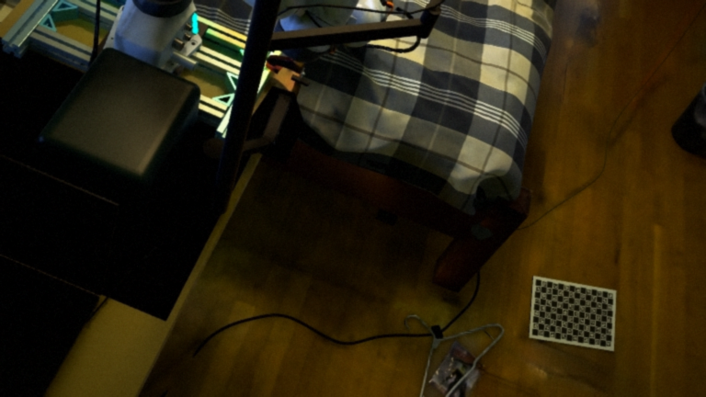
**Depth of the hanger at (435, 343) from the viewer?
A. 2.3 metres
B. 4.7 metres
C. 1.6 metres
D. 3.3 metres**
A

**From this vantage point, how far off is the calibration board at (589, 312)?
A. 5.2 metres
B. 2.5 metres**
B

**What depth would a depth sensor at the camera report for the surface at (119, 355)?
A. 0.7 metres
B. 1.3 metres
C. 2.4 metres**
B

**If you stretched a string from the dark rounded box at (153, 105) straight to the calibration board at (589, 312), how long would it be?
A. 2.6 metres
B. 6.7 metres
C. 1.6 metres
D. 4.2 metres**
C

